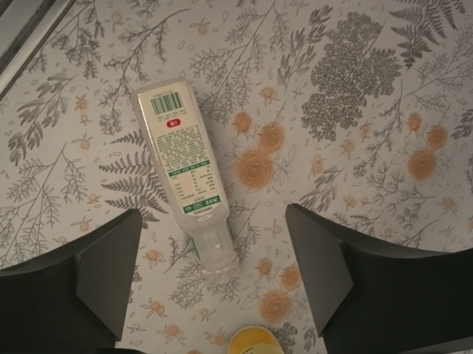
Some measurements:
| fingertips to the surface at (210,207) along approach axis | 57 mm |
| the clear bottle at (188,191) sideways correction | 24 mm left |
| the surface at (56,156) sideways distance from gripper | 165 mm left |
| fingertip plane to the surface at (56,156) | 120 mm |
| tool tip to the clear bottle at (188,191) along axis | 66 mm |
| side shift to align with the surface at (330,2) | 141 mm right |
